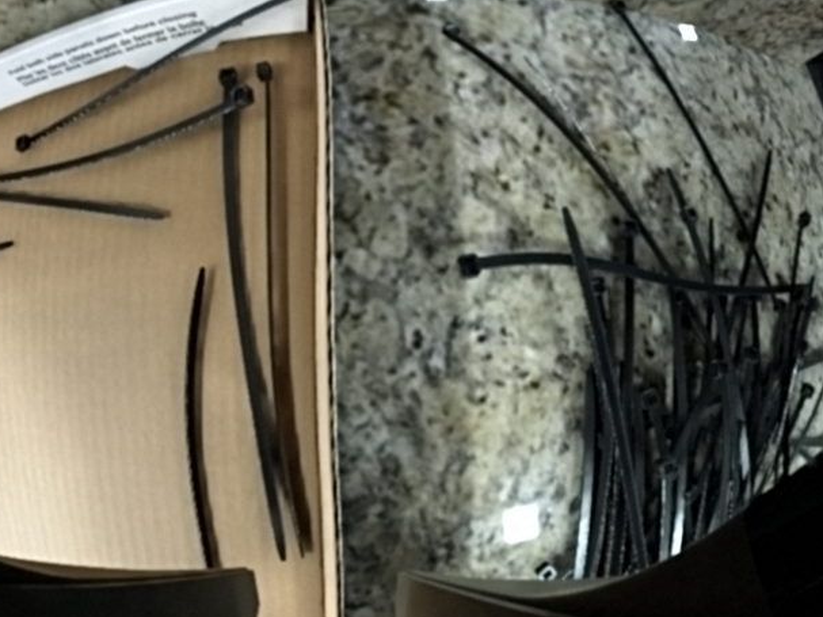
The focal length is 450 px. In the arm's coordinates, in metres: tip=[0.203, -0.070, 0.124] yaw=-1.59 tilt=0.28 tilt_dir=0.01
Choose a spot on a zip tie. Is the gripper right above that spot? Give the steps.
Zip tie: at (198, 301)
Going straight down, the gripper lands at: (333, 523)
Error right in the picture ~ -0.052 m
Error up in the picture ~ 0.067 m
Picture right, in the arm's axes = (cos(yaw), sin(yaw)) = (cos(-1.59), sin(-1.59)) = (-0.019, -1.000)
Picture up, in the arm's axes = (-sin(yaw), cos(yaw)) = (1.000, -0.019)
Move = error right * picture right + error up * picture up = -0.052 * (-0.019, -1.000) + 0.067 * (1.000, -0.019) = (0.068, 0.051) m
New position = tip + move = (0.203, -0.070) + (0.068, 0.051) = (0.271, -0.019) m
Length of the move = sqrt(0.068**2 + 0.051**2) = 0.085 m
Lined up (within 0.02 m)? 0.085 >= 0.02, so no
